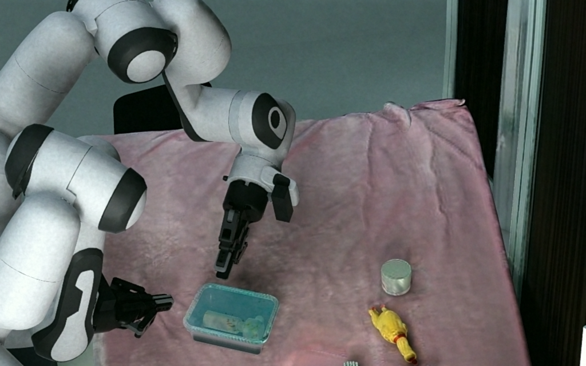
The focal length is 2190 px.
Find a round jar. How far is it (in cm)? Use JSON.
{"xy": [394, 283], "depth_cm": 384.5}
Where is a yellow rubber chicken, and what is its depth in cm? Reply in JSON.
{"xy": [383, 321], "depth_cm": 377.4}
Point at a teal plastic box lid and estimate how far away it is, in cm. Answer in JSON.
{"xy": [238, 315], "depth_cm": 377.7}
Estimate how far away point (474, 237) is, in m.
3.97
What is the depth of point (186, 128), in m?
3.89
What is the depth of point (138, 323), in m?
3.73
